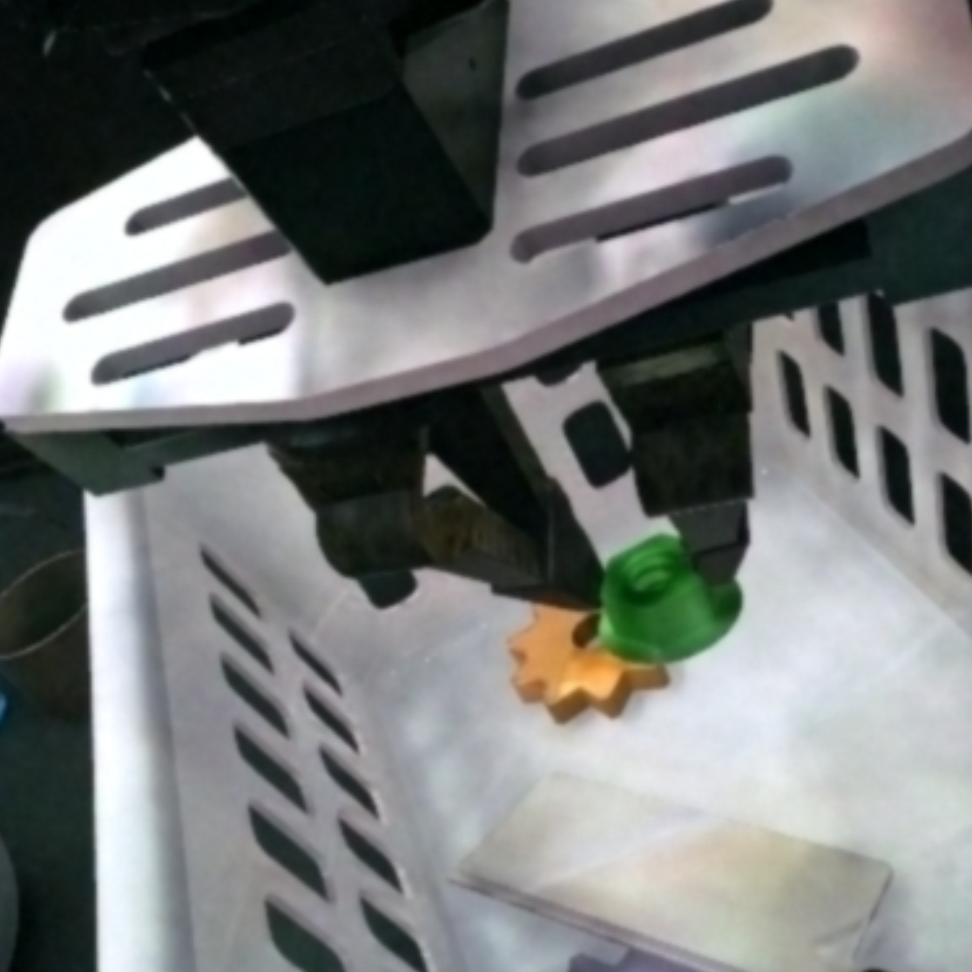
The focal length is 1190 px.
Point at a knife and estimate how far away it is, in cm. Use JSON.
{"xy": [578, 832], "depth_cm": 28.8}
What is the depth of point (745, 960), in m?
0.240
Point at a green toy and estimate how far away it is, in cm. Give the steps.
Pixel: (670, 597)
Endpoints: (606, 565), (710, 645)
Size in the image = √((710 - 606)² + (645 - 565)²) = 131 px
Actual size ≈ 3.0 cm
Depth = focal length · actual size / size in the image = 1190 · 3.0 / 131 = 27.3 cm
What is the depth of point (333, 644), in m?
0.353
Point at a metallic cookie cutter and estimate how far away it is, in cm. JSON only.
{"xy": [37, 631], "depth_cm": 46.4}
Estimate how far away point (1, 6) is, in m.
0.111
